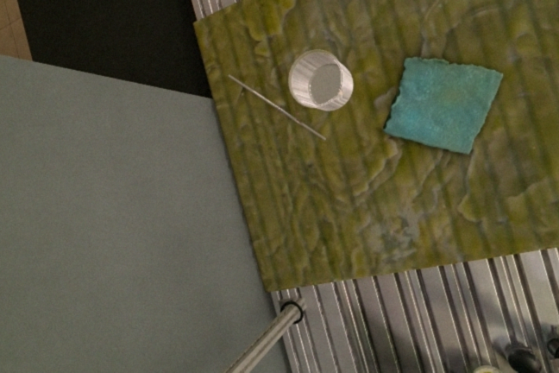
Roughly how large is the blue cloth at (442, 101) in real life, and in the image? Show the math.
Real span ≈ 14.6 cm
Edge pixels: (429, 145), (455, 63)
Span in pixels = √((455 − 429)² + (145 − 63)²) = 86 px
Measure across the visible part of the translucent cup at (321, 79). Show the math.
Real span ≈ 9.3 cm
Edge pixels: (299, 103), (339, 62)
Span in pixels = √((339 − 299)² + (103 − 62)²) = 57 px
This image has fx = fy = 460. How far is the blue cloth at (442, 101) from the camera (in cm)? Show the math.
Depth = focal length × real span ÷ span in pixels = 460 × 14.6 ÷ 86 = 78.1 cm
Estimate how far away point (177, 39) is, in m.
1.086
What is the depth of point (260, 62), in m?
0.943
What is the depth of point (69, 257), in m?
0.541
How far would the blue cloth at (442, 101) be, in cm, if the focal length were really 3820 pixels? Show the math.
Depth = focal length × real span ÷ span in pixels = 3820 × 14.6 ÷ 86 = 648.5 cm
